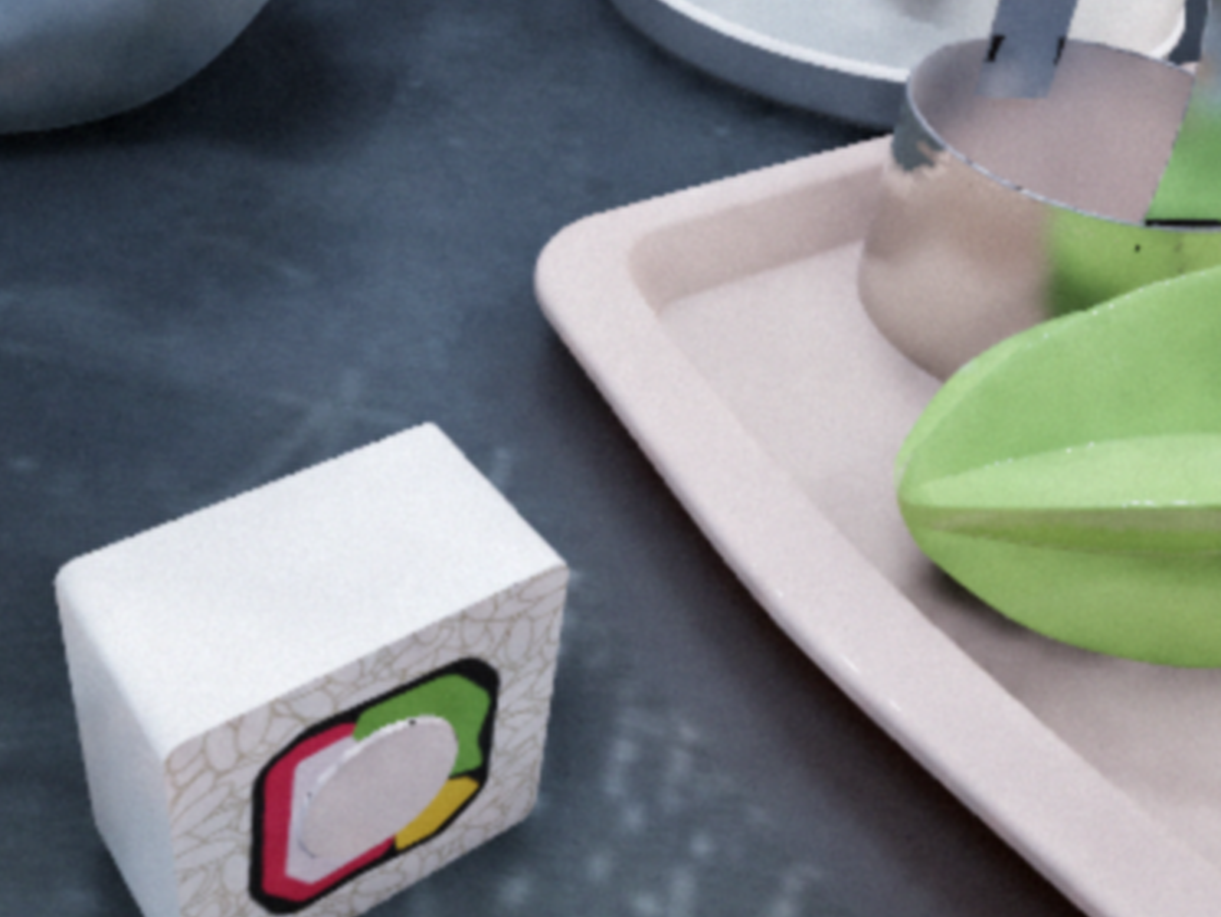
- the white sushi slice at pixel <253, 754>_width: 4.8 centimeters
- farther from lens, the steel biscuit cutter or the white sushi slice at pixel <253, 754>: The steel biscuit cutter
